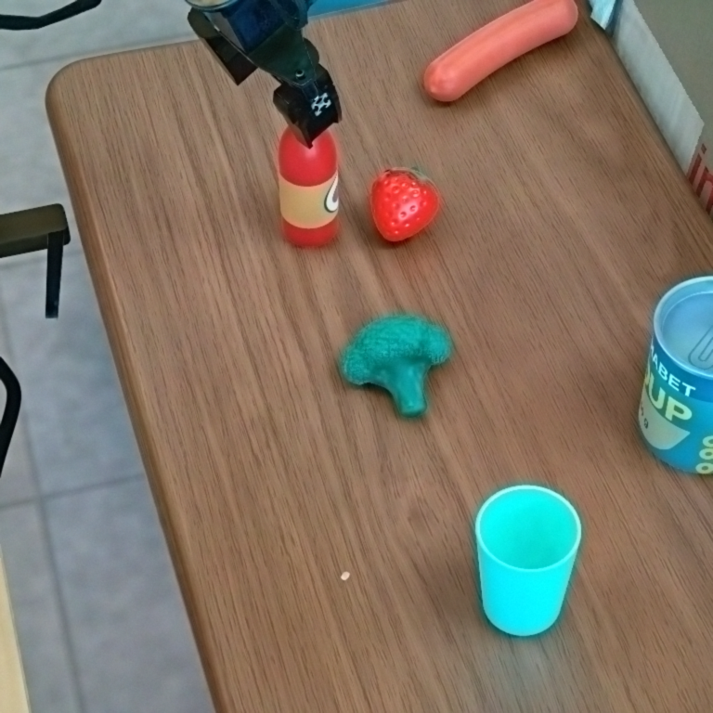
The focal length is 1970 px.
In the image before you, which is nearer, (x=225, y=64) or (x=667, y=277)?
(x=225, y=64)

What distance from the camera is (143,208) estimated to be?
112.3 centimetres

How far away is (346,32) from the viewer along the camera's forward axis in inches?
47.87

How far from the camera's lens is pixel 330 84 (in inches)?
37.98

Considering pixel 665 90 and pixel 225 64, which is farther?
pixel 665 90

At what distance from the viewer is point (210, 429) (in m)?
1.023

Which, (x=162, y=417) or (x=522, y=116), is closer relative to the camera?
(x=162, y=417)

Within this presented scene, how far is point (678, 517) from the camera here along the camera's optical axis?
985 mm

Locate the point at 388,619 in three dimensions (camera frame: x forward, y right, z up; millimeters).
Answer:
(949, 15, -127)

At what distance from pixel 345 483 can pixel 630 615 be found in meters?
0.159

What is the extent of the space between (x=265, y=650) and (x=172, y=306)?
22.4 centimetres

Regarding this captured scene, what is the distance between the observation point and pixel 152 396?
40.81 inches

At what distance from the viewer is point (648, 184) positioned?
1131 millimetres

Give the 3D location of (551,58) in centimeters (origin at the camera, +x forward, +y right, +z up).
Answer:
(119.9, 11.9, 18.2)

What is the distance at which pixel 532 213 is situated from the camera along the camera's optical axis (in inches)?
43.98

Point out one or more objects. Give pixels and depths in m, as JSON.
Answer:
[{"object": "red ketchup bottle", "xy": [316, 209], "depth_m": 1.077}, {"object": "red toy fruit", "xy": [395, 189], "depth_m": 1.079}, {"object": "turquoise cup", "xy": [529, 575], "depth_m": 0.891}, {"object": "green broccoli", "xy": [420, 343], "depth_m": 1.029}, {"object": "orange red sausage", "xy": [447, 82], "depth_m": 1.155}]

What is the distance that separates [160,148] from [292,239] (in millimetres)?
112

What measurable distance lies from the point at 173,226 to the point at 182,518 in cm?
20.1
